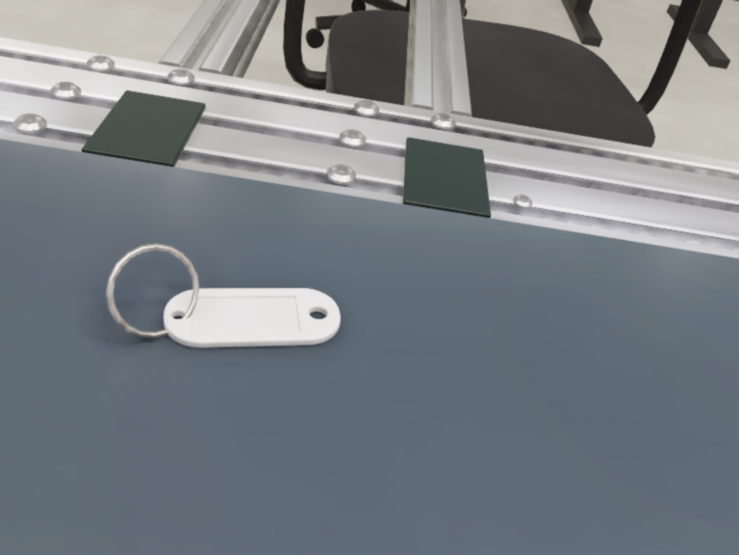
> Which is the more distant of the surface at (322, 488) and the white key tag near (239, 309)?
Looks like the white key tag near (239, 309).
> Work out how far the surface at (339, 538) is from the camera's viewpoint.
16.1 cm from the camera.
> Range to the surface at (97, 378)?
It's roughly 18.6 cm from the lens.
> From where this photo was taken, how far away is the surface at (378, 353)?
The camera is 20.7 cm from the surface at (378, 353).
> distance camera the surface at (136, 448)
The camera is 17.1 cm from the surface at (136, 448).
